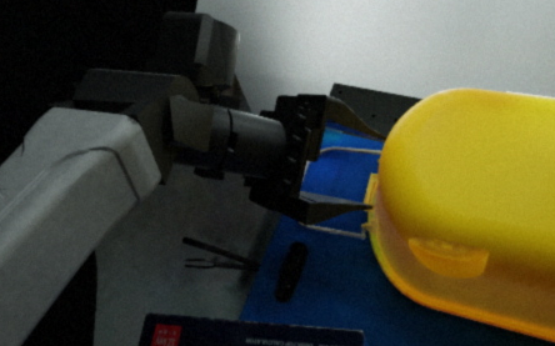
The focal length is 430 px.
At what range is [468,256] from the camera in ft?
1.160

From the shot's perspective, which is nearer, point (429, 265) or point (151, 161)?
point (151, 161)

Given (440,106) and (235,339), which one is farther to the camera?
(440,106)

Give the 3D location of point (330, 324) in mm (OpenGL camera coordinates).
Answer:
(57, -156, -456)

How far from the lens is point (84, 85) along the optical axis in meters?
0.287

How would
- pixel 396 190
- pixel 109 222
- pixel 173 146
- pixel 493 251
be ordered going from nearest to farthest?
pixel 109 222 → pixel 173 146 → pixel 493 251 → pixel 396 190

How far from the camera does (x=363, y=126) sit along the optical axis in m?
0.404

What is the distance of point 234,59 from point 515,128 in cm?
25.0

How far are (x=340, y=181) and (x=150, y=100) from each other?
30.7 cm

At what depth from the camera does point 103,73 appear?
295mm

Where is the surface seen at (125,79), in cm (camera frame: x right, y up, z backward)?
(-9.9, 6.2, -28.8)

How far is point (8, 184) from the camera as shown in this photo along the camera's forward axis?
0.724 feet

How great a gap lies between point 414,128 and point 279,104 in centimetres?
14.7

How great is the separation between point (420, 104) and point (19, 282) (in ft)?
1.111

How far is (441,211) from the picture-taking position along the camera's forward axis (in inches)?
13.42

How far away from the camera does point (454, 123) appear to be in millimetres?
374

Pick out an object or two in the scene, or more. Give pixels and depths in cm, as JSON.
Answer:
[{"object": "calculator box", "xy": [168, 334], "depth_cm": 35.1}, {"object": "yellow basin", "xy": [474, 242], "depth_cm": 33.0}]

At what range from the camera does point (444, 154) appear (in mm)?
363
